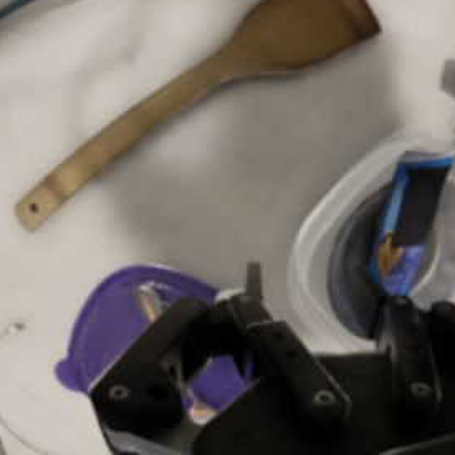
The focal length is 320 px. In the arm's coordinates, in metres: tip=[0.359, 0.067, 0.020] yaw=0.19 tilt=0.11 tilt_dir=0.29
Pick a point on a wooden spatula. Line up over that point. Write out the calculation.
Wooden spatula: pixel (270, 45)
Spot straight below the gripper: (294, 262)
Error right in the picture ≈ -0.017 m
Error up in the picture ≈ 0.133 m
Picture right, in the arm's axes = (cos(yaw), sin(yaw)) = (cos(0.19), sin(0.19)) = (0.982, 0.189)
Picture up, in the arm's axes = (-sin(yaw), cos(yaw)) = (-0.189, 0.982)
Move = error right × picture right + error up × picture up = -0.017 × (0.982, 0.189) + 0.133 × (-0.189, 0.982) = (-0.042, 0.127) m
Goal = tip + move = (0.359, 0.067) + (-0.042, 0.127) = (0.317, 0.194) m
Length of the move = √((-0.042)² + 0.127²) = 0.134 m
Lined up already (within 0.02 m)? 0.134 ≥ 0.02, so no
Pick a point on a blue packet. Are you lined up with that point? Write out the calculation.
Blue packet: pixel (406, 186)
Spot straight below the gripper: (294, 262)
Error right in the picture ≈ 0.067 m
Error up in the picture ≈ 0.050 m
Picture right, in the arm's axes = (cos(yaw), sin(yaw)) = (cos(0.19), sin(0.19)) = (0.982, 0.189)
Picture up, in the arm's axes = (-sin(yaw), cos(yaw)) = (-0.189, 0.982)
Move = error right × picture right + error up × picture up = 0.067 × (0.982, 0.189) + 0.050 × (-0.189, 0.982) = (0.056, 0.062) m
Goal = tip + move = (0.359, 0.067) + (0.056, 0.062) = (0.415, 0.129) m
Length of the move = √(0.056² + 0.062²) = 0.084 m
Lined up (within 0.02 m)? 0.084 ≥ 0.02, so no
